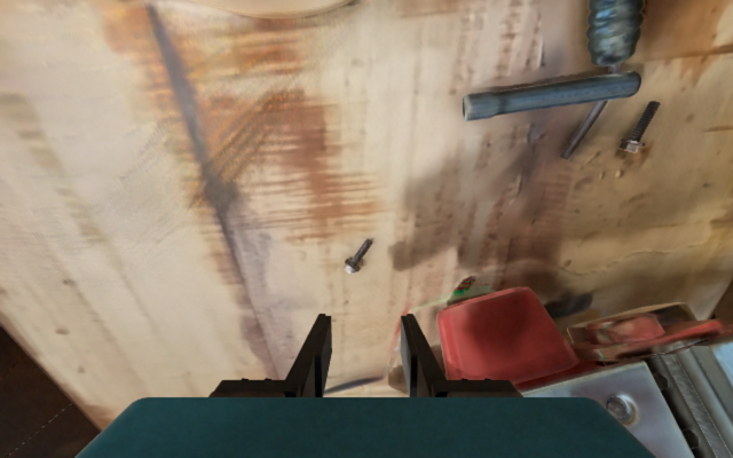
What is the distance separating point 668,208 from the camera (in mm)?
220

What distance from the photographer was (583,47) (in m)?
0.169

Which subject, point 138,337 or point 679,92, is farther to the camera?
point 138,337

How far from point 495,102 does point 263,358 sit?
0.268 m

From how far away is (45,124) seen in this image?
0.181 m

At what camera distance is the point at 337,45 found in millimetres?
165

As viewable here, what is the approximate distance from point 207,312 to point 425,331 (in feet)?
0.586

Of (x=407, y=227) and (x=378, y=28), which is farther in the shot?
(x=407, y=227)

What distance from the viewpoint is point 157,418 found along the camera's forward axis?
0.085 metres

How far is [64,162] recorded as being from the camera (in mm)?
192

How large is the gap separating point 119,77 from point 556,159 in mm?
253

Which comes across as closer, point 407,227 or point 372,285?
point 407,227

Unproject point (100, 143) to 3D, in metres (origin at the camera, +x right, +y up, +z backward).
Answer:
(-0.155, 0.050, -0.187)

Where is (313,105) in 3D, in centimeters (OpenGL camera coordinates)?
(-3.0, 6.9, -18.0)

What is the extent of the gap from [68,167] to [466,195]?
24.6 cm

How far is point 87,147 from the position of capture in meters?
0.188

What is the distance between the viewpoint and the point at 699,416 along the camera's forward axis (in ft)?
0.530
